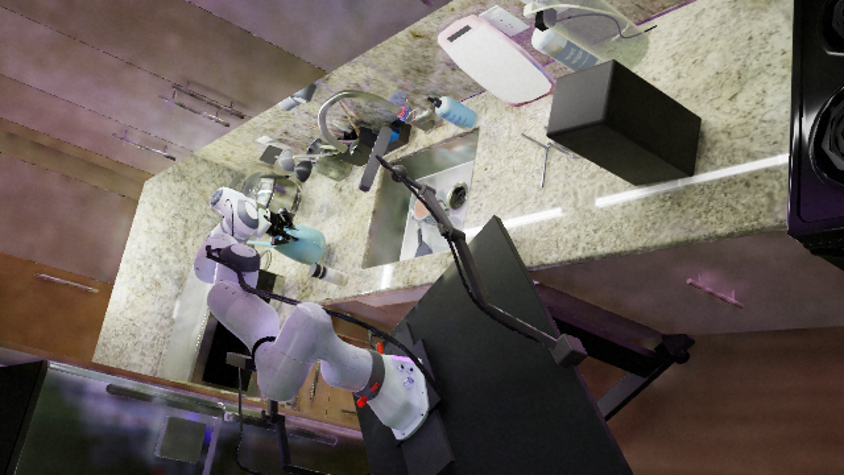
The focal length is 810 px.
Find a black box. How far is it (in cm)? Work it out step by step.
Location: (613, 129)
Edge pixels: (555, 84), (696, 162)
Apparent size = √((696 - 555)² + (162 - 84)²) = 161 px
Real size ≈ 34.2 cm
Depth = focal length × real size / apparent size = 810 × 34.2 / 161 = 172.1 cm
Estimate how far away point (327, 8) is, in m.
1.658
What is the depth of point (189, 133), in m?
2.419
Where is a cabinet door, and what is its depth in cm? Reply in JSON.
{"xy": [278, 74], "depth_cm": 196.6}
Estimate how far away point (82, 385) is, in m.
2.206
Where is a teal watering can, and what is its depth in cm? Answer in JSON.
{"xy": [311, 242], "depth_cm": 281.3}
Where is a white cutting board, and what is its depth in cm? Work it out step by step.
Location: (485, 46)
Edge pixels: (451, 24), (540, 98)
Apparent size = √((540 - 451)² + (98 - 24)²) = 116 px
Real size ≈ 31.9 cm
Depth = focal length × real size / apparent size = 810 × 31.9 / 116 = 222.8 cm
